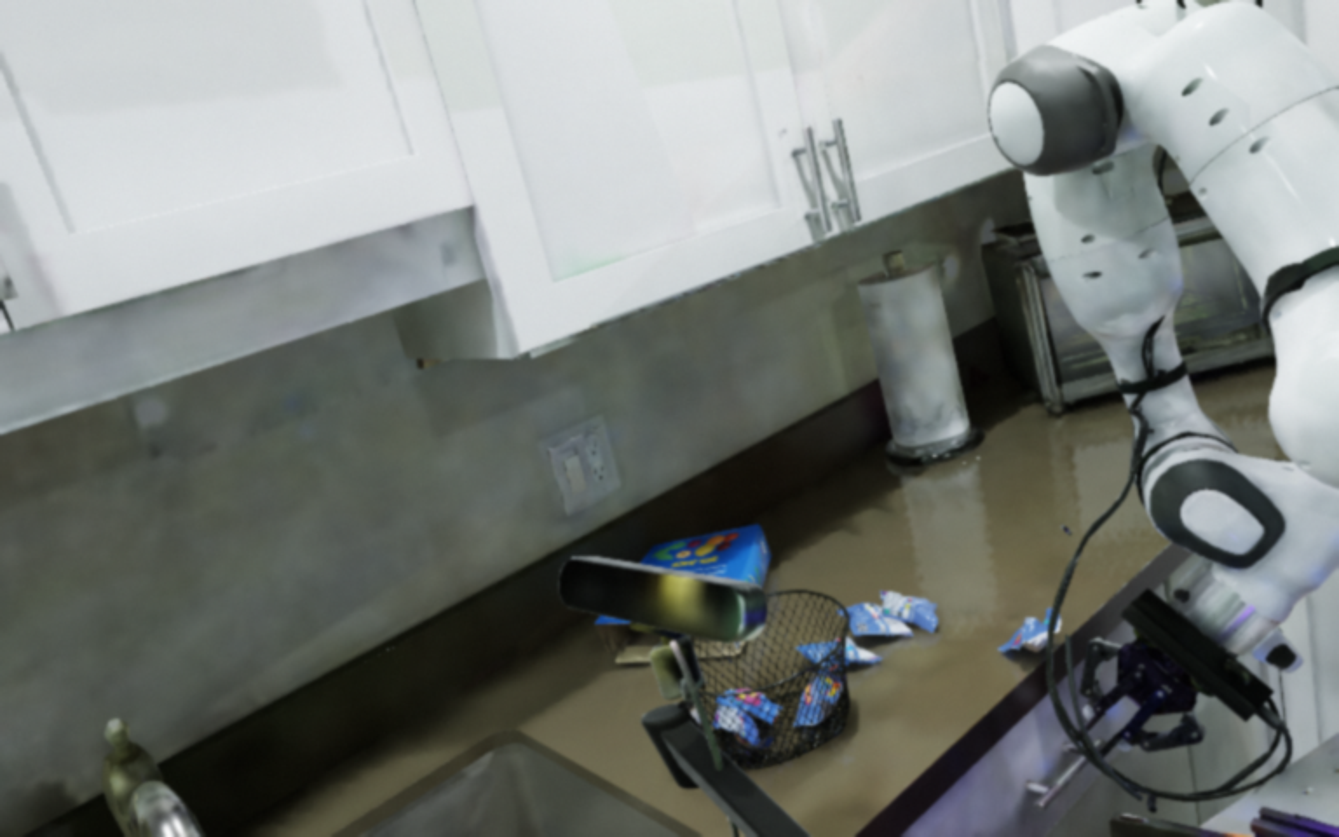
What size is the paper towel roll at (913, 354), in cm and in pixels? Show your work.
Actual size ≈ 29.7 cm
Edge pixels: (896, 275), (935, 449)
Size in the image = √((935 − 896)² + (449 − 275)²) = 178 px
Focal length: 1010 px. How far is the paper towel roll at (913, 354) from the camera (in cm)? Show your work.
Depth = focal length × actual size ÷ size in the image = 1010 × 29.7 ÷ 178 = 168.5 cm
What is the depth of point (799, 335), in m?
1.710
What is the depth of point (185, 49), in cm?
81.9
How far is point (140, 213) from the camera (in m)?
0.804
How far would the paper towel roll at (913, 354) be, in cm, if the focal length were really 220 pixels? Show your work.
Depth = focal length × actual size ÷ size in the image = 220 × 29.7 ÷ 178 = 36.7 cm
